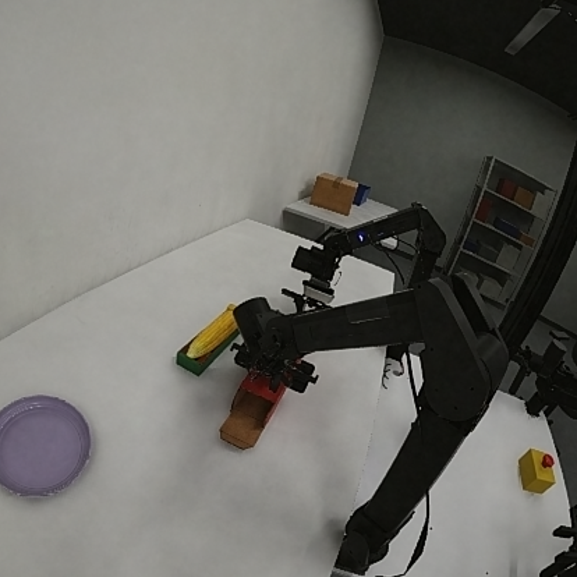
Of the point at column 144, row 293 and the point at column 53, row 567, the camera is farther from the point at column 144, row 293.
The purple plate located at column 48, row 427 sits 383 mm from the camera.
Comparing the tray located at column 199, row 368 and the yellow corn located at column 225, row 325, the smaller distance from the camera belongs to the tray.
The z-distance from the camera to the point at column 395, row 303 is 271 mm.
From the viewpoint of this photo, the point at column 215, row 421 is 523 mm away.
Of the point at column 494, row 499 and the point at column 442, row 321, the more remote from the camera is the point at column 494, row 499.
